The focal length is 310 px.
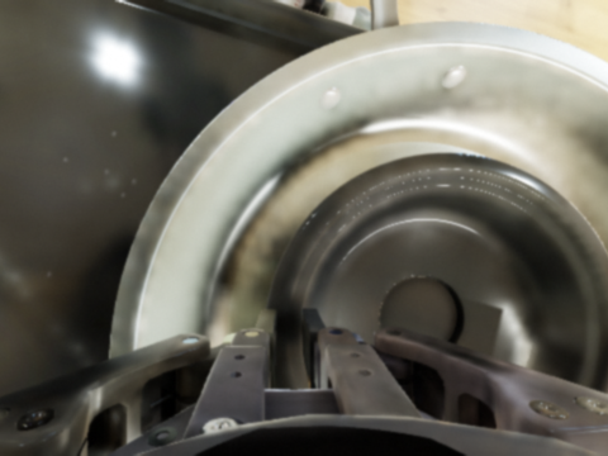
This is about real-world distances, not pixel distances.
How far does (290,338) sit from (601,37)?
186.5 centimetres

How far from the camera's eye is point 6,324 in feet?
0.566

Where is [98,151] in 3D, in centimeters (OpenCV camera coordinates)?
(-13.1, -4.8, 18.5)

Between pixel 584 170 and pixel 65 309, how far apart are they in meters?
0.326

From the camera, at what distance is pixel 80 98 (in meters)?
0.184

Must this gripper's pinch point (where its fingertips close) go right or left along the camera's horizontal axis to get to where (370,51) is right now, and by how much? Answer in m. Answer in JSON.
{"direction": "right", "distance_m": 0.039}

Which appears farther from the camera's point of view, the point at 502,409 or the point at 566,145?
the point at 566,145

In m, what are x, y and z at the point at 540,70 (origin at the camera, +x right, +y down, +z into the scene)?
(0.120, -0.081, 0.169)

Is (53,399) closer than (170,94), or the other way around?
(53,399)

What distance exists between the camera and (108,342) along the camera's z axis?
181 mm

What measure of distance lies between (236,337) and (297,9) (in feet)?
0.666

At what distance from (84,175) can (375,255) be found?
0.608 ft

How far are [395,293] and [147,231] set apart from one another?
0.142m

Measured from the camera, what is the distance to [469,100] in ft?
0.614

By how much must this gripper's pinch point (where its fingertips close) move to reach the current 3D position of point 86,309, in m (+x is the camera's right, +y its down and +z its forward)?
(-0.128, 0.002, 0.034)

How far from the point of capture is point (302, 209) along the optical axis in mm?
185

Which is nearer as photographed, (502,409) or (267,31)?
(502,409)

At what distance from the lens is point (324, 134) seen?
181 mm

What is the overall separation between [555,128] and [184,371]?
23.0cm

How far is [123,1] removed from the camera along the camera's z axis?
7.51 inches

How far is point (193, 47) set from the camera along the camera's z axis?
0.196m

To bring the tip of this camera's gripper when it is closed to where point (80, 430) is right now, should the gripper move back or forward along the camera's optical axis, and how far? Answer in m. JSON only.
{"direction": "back", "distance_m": 0.089}

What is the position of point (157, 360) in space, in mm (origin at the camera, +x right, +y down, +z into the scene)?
(-40, 36, 79)

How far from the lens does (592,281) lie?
172mm

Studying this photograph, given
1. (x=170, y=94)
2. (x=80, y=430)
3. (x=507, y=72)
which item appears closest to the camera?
(x=80, y=430)

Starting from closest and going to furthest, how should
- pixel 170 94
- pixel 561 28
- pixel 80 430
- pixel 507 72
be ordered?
1. pixel 80 430
2. pixel 507 72
3. pixel 170 94
4. pixel 561 28

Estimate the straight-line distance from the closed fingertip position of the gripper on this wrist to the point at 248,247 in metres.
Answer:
0.056
